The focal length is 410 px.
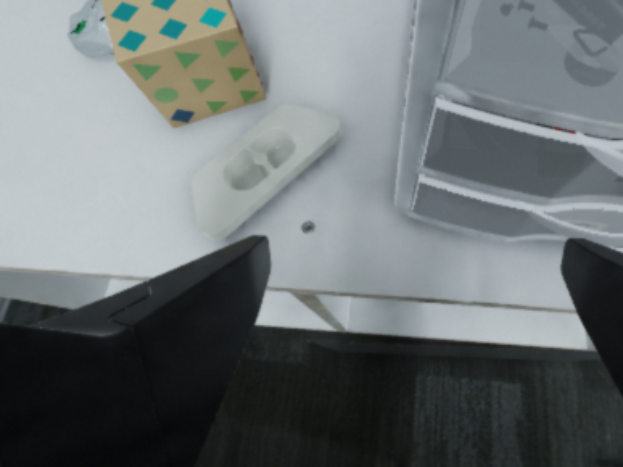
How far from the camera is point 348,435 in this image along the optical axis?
964 millimetres

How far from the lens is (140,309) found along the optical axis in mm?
71

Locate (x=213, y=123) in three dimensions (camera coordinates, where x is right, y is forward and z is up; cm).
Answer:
(-5.4, 25.6, 6.8)

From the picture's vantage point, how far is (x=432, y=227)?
215mm

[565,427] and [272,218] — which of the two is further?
[565,427]

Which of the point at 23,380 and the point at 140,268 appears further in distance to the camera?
the point at 140,268

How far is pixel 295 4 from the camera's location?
0.902ft

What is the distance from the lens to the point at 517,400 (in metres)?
0.916

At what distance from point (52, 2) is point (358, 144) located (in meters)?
0.233

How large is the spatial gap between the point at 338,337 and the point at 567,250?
0.434m

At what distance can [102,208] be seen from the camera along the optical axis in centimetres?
24.9

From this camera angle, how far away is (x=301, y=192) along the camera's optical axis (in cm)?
23.3

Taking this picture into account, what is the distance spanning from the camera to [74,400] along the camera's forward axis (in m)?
0.058

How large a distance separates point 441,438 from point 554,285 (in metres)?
0.869

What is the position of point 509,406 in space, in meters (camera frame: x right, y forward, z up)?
(0.476, 0.916, -0.402)

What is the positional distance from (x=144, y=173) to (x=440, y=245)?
0.563ft

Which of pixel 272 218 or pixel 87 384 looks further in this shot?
pixel 272 218

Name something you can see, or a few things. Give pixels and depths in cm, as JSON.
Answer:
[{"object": "tan patterned box", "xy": [147, 15], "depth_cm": 20.9}]
